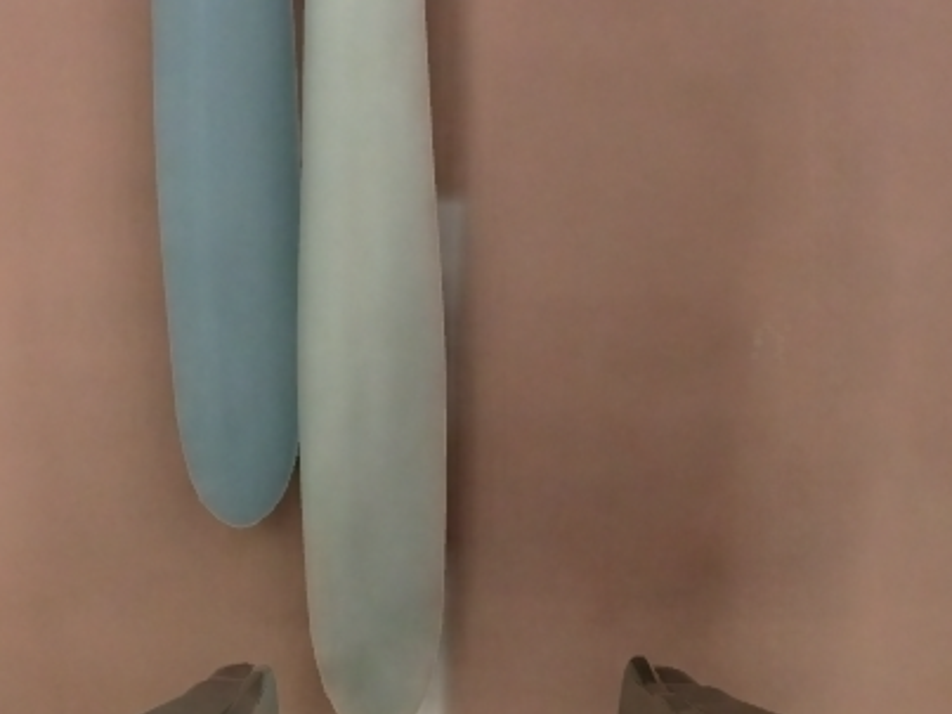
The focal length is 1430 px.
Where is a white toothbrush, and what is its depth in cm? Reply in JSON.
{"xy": [372, 670], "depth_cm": 14.5}
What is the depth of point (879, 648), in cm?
15.5
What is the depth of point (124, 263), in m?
0.147
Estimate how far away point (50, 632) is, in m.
0.154
